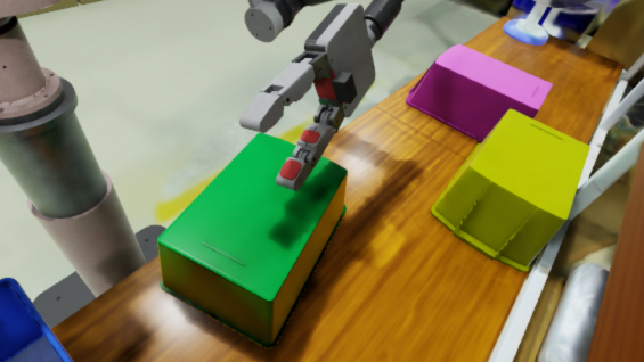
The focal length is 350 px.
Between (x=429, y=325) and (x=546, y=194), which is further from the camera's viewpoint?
(x=546, y=194)

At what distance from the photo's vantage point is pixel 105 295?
0.557m

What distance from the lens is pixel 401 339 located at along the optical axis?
0.586m

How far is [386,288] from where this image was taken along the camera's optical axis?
2.111 ft

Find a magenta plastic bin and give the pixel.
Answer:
[457, 95]

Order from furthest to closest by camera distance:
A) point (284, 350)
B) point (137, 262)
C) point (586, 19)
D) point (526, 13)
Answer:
point (526, 13)
point (586, 19)
point (137, 262)
point (284, 350)

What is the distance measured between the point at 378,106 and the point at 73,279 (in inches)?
46.39

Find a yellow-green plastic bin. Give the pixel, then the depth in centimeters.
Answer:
[523,157], 73.3 centimeters

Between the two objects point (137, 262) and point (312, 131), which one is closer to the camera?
point (312, 131)

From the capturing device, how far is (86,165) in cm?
66.9

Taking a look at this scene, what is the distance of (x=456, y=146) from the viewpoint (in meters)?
0.953

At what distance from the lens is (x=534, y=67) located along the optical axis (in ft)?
4.403

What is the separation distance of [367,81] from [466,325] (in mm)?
457

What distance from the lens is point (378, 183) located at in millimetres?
816

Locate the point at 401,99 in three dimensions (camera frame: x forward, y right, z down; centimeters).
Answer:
(106.4, 23.9, -24.5)

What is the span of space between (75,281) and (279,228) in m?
1.066

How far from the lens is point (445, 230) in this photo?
75.4 cm

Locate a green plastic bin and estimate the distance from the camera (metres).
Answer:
[279,230], 0.525 metres

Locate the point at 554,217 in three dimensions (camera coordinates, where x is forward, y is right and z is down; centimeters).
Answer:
(63.9, 41.3, 6.6)

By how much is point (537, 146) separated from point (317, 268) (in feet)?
1.763
